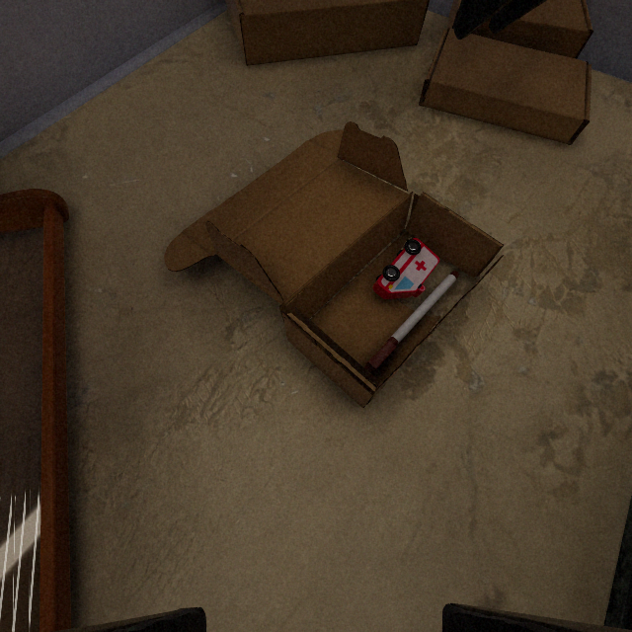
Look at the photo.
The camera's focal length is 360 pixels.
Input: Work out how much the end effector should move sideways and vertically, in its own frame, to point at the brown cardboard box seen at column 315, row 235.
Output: Left: 2 millimetres, up: 97 millimetres
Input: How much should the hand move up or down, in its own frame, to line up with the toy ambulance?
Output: Up: 53 millimetres
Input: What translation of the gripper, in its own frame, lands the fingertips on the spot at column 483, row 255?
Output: Right: 154 millimetres, up: 79 millimetres, forward: 277 millimetres
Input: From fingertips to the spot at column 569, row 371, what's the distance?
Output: 347 millimetres
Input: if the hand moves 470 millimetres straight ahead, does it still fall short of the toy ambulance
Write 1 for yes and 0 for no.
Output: 0
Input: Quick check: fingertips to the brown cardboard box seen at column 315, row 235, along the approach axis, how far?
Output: 275 millimetres
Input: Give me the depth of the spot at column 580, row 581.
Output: 262 millimetres
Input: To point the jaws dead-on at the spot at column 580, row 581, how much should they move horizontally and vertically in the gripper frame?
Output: Right: 189 millimetres, down: 157 millimetres
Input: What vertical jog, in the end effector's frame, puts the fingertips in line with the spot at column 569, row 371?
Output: Down: 27 millimetres
